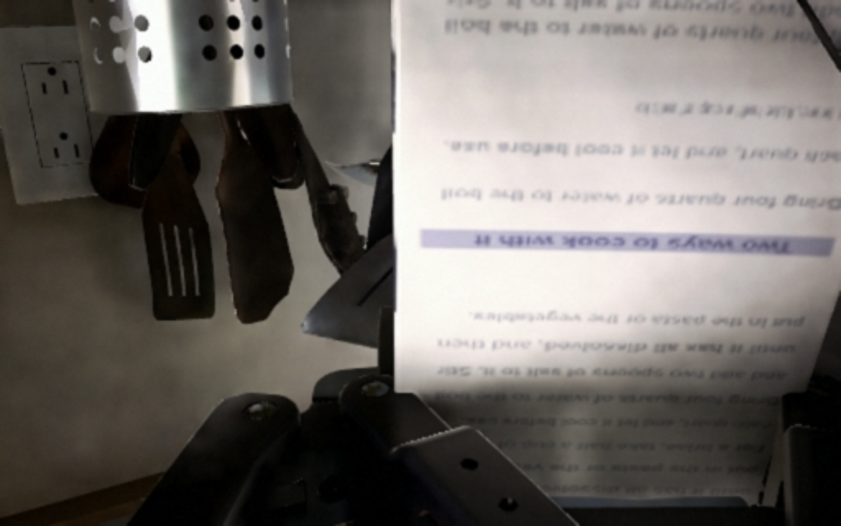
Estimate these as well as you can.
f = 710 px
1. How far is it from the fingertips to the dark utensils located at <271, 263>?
31.2 centimetres.
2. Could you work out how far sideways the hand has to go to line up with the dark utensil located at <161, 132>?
Left: 16.8 centimetres.
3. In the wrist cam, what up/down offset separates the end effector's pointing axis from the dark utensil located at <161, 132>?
Up: 1.2 centimetres.
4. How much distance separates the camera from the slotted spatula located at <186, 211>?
47.7 centimetres.
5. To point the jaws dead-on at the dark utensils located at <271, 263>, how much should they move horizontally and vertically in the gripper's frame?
Left: 11.9 centimetres, down: 7.8 centimetres.
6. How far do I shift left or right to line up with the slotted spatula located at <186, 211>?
Left: 18.1 centimetres.
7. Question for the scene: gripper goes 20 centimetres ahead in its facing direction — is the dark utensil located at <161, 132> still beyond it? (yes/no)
Yes.
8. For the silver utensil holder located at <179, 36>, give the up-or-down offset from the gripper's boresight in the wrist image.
Up: 6.3 centimetres.
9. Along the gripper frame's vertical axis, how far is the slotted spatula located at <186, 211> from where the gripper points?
Down: 5.1 centimetres.
